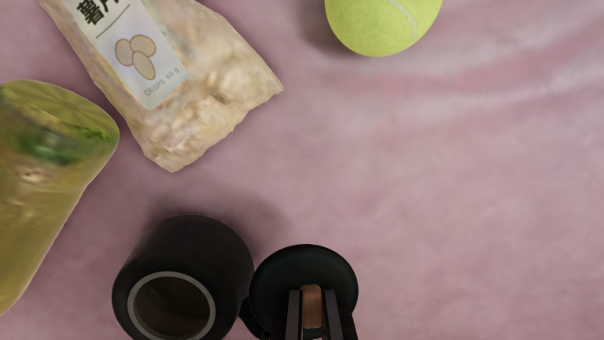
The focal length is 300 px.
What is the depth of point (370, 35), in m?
0.159
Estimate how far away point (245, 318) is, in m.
0.213
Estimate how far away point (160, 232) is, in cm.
21.1
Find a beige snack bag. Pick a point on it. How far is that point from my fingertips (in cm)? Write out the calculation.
Where the fingertips would meet: pixel (311, 314), depth ≈ 15.0 cm
Beige snack bag: pixel (126, 47), depth ≈ 18.3 cm
Forward = object depth − fingertip depth = 18.3 − 15.0 = 3.3 cm
Right of the fingertips ≈ -11.3 cm
Down from the fingertips ≈ -14.8 cm
Total distance = √(forward² + right² + down²) = √(3.3² + (-11.3)² + (-14.8)²) = 18.9 cm
